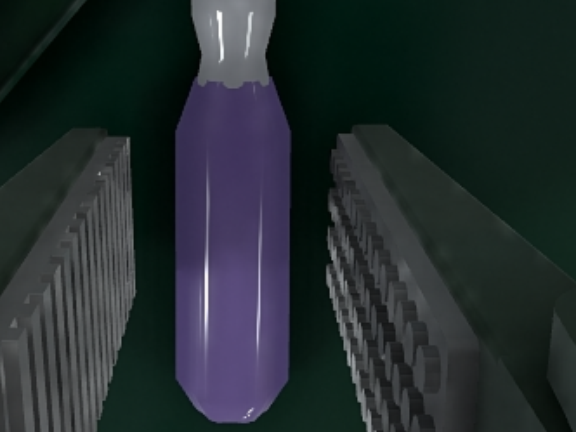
Behind the surface at [507, 242], at a greater camera distance, sits the surface at [262, 382], by 2.1 inches.
The segment joining the purple handled screwdriver near [238, 335] and the surface at [262, 382] has a length of 0.3 inches.
Measured from the camera, the surface at [7, 47] is 4.4 inches away.
The distance between the lens and the purple handled screwdriver near [238, 335] is 5.0 inches.
